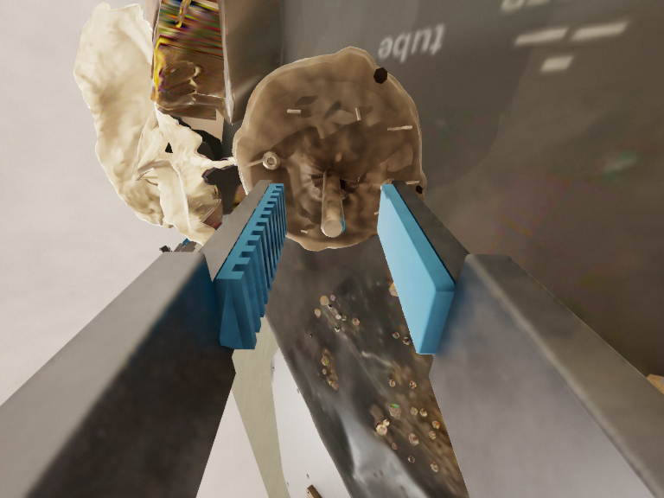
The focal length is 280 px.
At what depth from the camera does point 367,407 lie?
8.63 inches

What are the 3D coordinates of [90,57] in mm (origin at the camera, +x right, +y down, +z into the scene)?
(-263, -208, 293)

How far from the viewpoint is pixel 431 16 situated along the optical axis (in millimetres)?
136

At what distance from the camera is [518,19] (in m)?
0.109

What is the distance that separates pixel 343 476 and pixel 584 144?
1.027 ft

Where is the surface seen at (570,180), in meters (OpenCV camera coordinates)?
(0.087, -0.025, 0.104)

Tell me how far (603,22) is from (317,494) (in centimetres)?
87.0

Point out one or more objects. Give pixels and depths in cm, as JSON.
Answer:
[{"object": "crumpled beige cloth", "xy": [123, 60], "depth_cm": 31.1}]

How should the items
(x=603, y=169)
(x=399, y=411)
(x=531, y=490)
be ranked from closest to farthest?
(x=531, y=490) < (x=603, y=169) < (x=399, y=411)

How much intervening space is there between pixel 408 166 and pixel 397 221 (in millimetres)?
65

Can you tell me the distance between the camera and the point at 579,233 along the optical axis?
0.104m

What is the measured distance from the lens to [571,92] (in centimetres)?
10.0

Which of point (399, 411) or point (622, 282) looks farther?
point (399, 411)

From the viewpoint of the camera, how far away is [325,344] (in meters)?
0.257

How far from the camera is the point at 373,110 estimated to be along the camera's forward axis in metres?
0.108

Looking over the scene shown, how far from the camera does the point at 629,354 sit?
0.321 ft

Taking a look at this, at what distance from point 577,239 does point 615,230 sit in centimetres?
1.0

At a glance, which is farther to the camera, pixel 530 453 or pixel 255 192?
pixel 255 192
